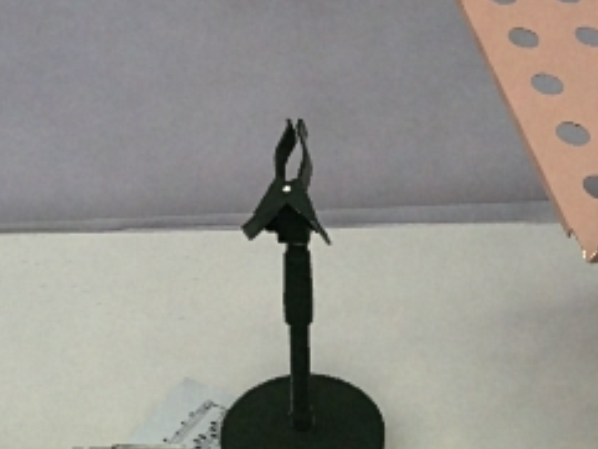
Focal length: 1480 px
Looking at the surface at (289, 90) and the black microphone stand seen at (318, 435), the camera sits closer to the black microphone stand seen at (318, 435).
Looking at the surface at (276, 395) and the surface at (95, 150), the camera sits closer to the surface at (276, 395).
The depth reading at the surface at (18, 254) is 47.3 inches.
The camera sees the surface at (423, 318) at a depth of 44.2 inches.
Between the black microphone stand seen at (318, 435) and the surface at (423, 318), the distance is 6.3 inches.
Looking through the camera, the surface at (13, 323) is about 44.6 inches away.
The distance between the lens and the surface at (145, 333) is 44.0 inches.
